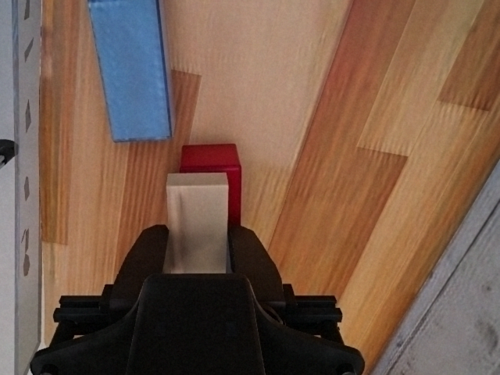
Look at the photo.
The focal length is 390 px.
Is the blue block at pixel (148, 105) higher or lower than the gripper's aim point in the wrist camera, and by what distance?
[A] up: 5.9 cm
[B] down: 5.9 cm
A
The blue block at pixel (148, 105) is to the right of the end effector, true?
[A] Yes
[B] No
B
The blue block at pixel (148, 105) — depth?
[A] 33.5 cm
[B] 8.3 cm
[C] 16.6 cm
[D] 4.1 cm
C
